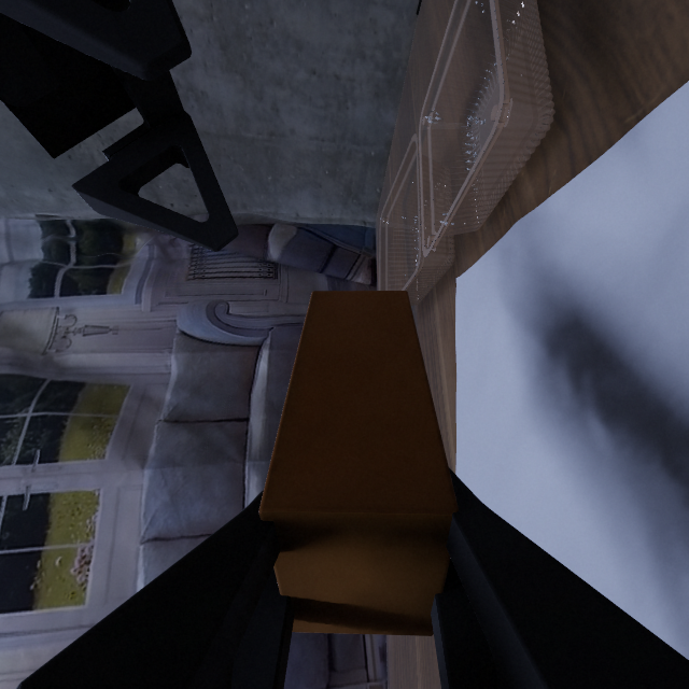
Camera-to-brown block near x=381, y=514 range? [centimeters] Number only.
7.2
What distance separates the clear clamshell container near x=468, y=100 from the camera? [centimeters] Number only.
31.0
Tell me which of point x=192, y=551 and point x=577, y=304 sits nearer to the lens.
point x=192, y=551
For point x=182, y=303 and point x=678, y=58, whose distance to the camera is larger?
point x=182, y=303
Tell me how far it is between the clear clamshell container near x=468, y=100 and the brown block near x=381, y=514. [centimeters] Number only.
34.3
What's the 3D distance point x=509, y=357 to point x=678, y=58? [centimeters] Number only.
14.9
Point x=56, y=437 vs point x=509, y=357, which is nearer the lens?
point x=509, y=357
